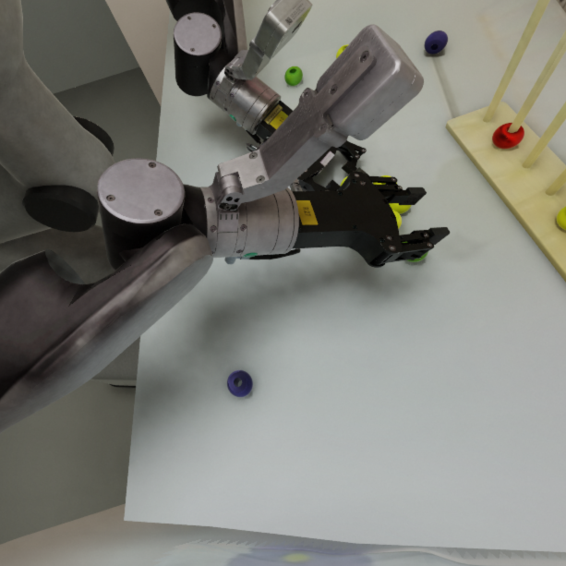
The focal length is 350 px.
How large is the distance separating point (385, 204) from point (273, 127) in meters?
0.188

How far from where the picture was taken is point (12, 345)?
175 mm

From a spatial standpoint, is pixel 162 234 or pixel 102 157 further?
pixel 102 157

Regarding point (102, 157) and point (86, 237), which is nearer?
point (102, 157)

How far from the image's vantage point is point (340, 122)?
7.62 inches

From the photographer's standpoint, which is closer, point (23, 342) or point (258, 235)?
point (23, 342)

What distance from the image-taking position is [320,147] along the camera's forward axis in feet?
0.699

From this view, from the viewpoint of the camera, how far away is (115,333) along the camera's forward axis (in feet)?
0.661

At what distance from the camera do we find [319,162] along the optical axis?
0.444m

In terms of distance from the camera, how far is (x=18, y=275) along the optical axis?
18.6cm

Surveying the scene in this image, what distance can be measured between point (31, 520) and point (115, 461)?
1.086ft

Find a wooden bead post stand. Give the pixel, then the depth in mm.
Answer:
[523,173], 449 mm

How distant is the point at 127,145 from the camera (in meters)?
1.602

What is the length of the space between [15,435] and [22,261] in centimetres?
135.7

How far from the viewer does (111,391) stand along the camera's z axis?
115.5 centimetres

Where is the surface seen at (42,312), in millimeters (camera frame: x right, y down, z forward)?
(-143, 17, 182)

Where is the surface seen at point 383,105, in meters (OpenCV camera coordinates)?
(0.048, -0.093, 0.190)

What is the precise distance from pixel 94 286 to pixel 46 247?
583 millimetres
